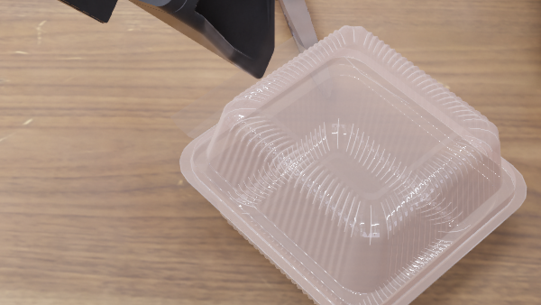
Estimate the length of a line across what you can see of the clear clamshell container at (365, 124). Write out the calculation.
Real size ≈ 11.5 cm
Opposite edges: (253, 244), (438, 82)
Size in the image = √((438 − 253)² + (244 − 82)²) = 246 px
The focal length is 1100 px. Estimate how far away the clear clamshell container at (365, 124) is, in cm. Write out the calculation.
Distance from the camera = focal length × real size / size in the image = 1100 × 11.5 / 246 = 51.4 cm
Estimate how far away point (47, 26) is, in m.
0.656
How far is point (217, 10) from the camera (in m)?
0.340
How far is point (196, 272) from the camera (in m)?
0.545
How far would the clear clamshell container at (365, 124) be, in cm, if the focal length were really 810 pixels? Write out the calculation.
Distance from the camera = focal length × real size / size in the image = 810 × 11.5 / 246 = 37.9 cm
